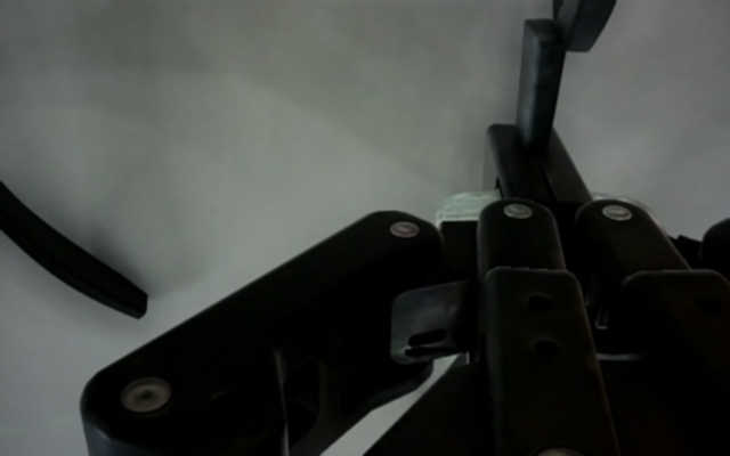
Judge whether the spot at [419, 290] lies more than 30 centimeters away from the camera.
No.
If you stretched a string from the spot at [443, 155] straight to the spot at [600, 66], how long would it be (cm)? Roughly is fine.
Roughly 4 centimeters.
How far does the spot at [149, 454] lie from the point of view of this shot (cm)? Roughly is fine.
Roughly 8 centimeters.
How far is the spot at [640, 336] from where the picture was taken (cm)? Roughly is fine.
Roughly 10 centimeters.
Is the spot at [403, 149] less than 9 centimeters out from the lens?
No.
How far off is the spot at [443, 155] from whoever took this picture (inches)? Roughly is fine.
Roughly 7 inches.
